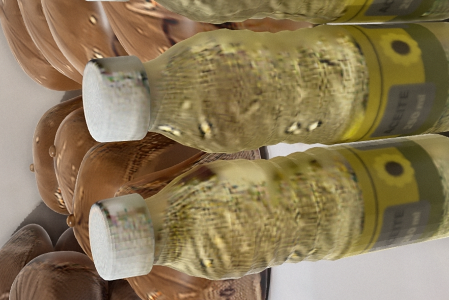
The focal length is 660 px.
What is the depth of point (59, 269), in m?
0.600
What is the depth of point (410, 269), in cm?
34.4
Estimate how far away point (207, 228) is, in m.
0.240
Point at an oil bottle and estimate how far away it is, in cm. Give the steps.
Location: (331, 75)
Opposite edges: (295, 30), (299, 142)
Size in the image = √((299 − 295)² + (142 − 30)²) = 112 px
True size ≈ 4.3 cm
Distance from the camera = focal length × true size ÷ size in the image = 660 × 4.3 ÷ 112 = 25.3 cm
